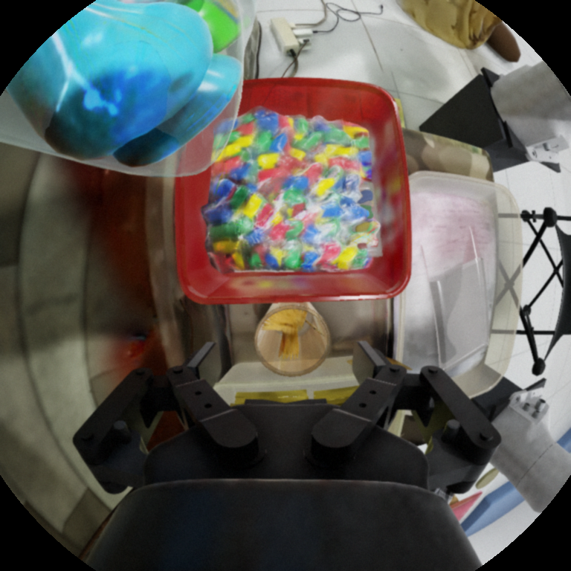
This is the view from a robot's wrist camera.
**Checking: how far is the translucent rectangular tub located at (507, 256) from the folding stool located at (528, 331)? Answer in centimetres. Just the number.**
31.4

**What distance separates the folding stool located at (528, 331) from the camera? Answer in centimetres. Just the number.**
32.2

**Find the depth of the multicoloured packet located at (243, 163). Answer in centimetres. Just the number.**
20.1

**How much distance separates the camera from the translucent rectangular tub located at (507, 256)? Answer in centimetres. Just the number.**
21.3

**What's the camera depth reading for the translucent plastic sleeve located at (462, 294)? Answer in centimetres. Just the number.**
21.9

